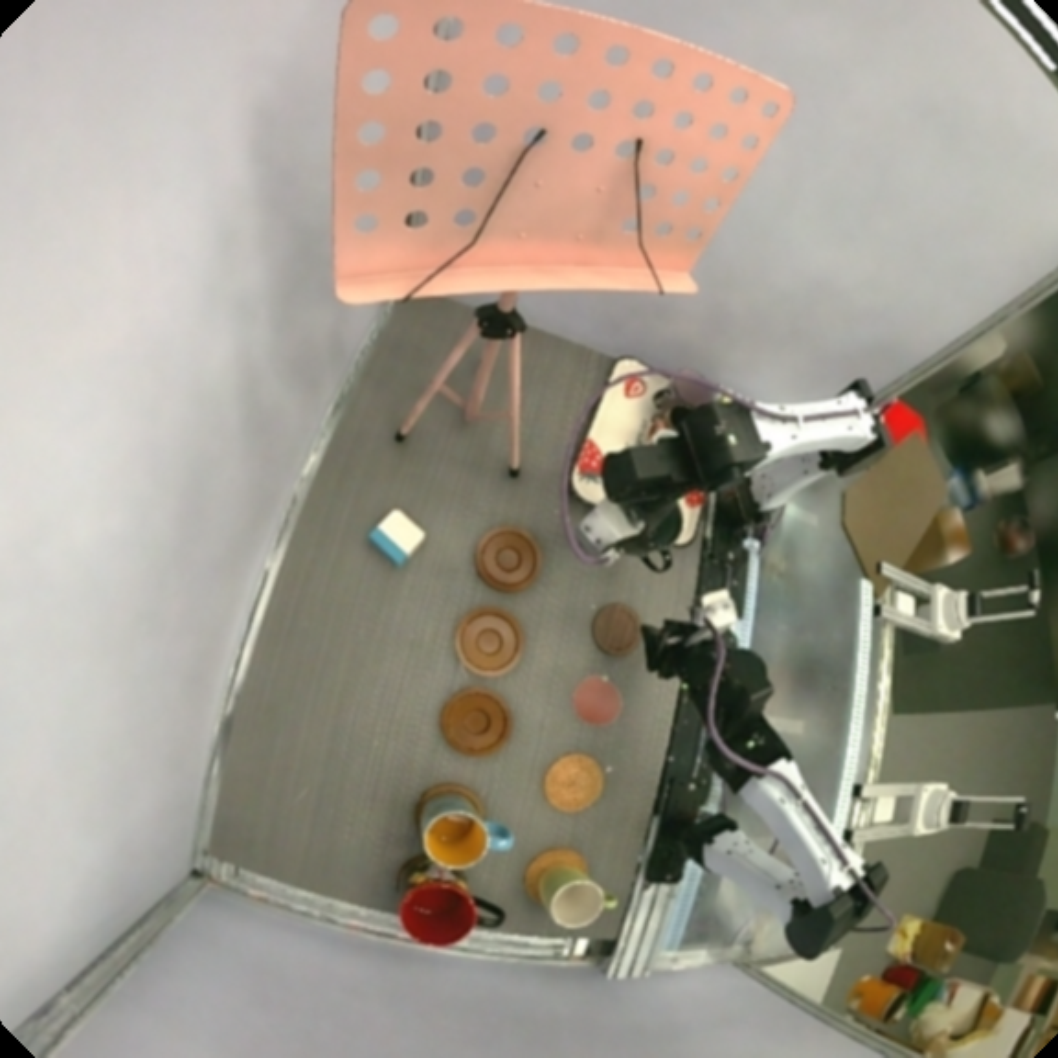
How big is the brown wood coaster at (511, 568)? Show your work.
Actual span ≈ 11.1 cm
Edges: (507, 525), (507, 593)
Apparent span = 593 − 525 = 68 px
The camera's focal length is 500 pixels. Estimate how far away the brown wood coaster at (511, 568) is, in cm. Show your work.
Depth = focal length × actual span ÷ apparent span = 500 × 11.1 ÷ 68 = 81.6 cm
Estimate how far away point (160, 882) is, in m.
0.437
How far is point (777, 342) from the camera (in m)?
0.879
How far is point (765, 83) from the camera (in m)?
0.284
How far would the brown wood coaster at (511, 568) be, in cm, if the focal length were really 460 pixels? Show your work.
Depth = focal length × actual span ÷ apparent span = 460 × 11.1 ÷ 68 = 75.1 cm
